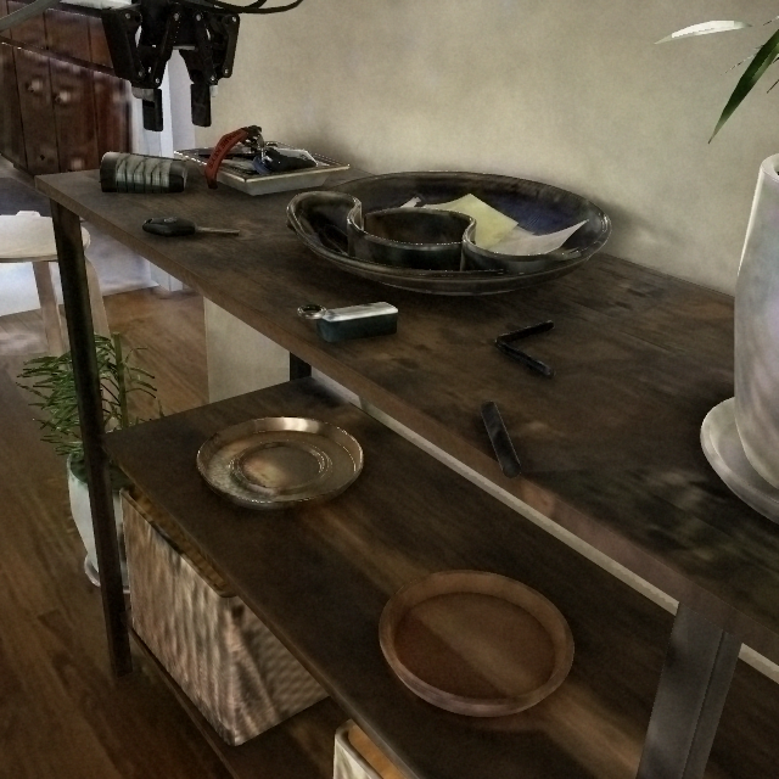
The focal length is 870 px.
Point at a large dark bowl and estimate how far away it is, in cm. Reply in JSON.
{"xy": [452, 267], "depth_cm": 69.3}
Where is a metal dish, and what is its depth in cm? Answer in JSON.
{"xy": [257, 477], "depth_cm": 106.1}
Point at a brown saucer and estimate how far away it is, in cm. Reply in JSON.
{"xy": [460, 616], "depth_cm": 84.8}
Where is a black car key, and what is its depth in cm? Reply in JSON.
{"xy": [172, 224], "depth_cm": 81.6}
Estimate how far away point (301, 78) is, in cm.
117.8
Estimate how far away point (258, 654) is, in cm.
103.4
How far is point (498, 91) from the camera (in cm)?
90.8
